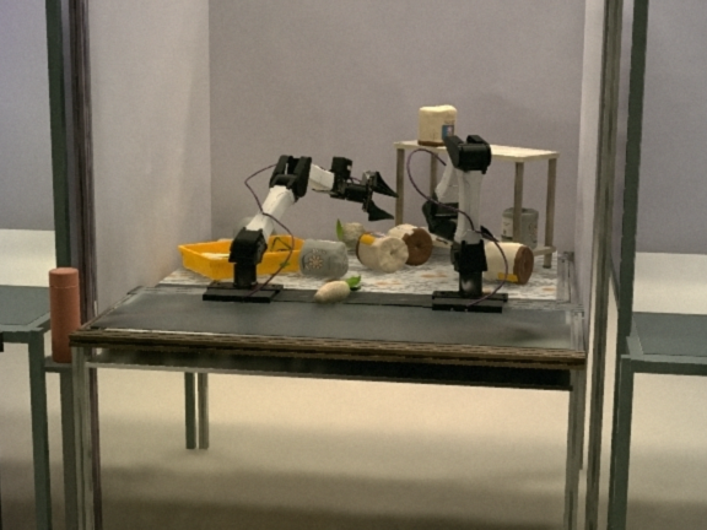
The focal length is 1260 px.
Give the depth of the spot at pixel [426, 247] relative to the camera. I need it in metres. About 3.78 meters
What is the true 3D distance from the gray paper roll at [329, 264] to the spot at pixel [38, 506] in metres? About 1.03 meters
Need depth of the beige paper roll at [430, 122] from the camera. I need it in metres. About 3.79 meters
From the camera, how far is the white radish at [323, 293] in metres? About 3.28 meters
